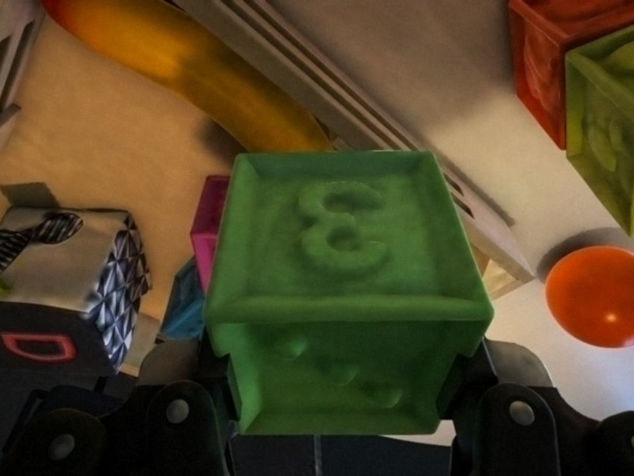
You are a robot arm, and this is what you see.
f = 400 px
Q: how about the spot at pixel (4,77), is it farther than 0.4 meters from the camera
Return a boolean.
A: false
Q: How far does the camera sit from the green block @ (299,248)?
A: around 0.086 meters
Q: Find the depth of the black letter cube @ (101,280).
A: around 0.231 meters
